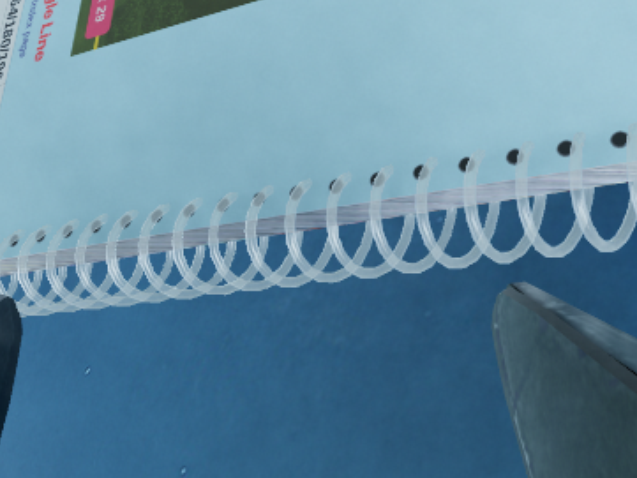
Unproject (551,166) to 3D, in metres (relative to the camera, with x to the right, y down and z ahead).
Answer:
(0.047, -0.015, 0.172)

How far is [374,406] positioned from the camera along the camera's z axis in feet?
1.256

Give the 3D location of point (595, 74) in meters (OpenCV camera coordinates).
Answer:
(0.058, -0.034, 0.173)

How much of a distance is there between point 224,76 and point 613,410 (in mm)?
147

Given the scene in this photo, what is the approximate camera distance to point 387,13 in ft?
0.667

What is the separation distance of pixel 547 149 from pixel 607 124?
13mm

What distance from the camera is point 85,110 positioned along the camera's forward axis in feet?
0.801

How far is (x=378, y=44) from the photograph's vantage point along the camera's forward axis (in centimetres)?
20.1

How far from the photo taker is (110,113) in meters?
0.239

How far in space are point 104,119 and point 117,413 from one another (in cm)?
29.8

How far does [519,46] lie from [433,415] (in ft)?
0.701

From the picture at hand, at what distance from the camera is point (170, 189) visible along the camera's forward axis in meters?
0.218

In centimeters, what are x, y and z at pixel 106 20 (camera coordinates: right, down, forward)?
(-6.7, -6.9, 25.4)

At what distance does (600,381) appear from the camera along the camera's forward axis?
0.107 meters

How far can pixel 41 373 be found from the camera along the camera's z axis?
1.845 ft

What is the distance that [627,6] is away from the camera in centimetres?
17.5

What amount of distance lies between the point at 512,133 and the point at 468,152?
10 millimetres
